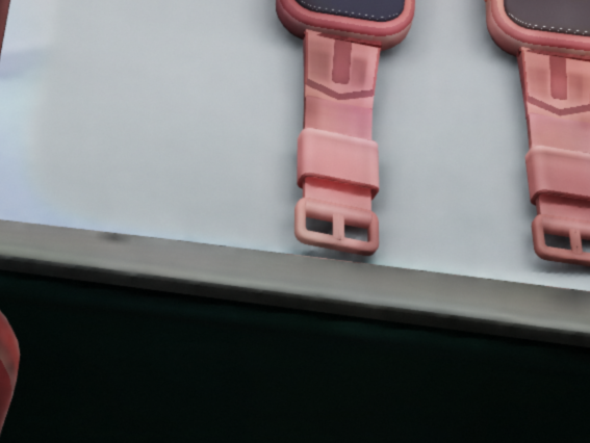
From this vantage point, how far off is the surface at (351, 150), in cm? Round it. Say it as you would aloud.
Fifty-one centimetres.
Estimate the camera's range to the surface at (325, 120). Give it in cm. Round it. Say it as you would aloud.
Fifty-two centimetres.
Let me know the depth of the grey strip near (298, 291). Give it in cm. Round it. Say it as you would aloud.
Forty-eight centimetres.
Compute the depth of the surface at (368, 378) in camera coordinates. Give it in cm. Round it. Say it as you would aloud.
Forty-seven centimetres.
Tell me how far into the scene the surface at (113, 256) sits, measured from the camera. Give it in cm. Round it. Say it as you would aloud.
Forty-seven centimetres.
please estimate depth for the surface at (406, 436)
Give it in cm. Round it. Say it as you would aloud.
Forty-six centimetres.
